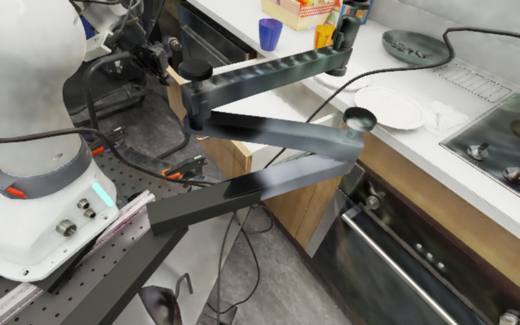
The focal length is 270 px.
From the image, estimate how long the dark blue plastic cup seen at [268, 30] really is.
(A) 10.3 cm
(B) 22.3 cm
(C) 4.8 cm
A
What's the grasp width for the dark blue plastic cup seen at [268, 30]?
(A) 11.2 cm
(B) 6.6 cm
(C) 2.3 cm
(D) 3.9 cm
B
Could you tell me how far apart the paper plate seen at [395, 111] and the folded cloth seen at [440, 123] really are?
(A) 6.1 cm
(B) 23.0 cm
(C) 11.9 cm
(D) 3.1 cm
C
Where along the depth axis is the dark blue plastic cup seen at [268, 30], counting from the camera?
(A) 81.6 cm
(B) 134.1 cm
A
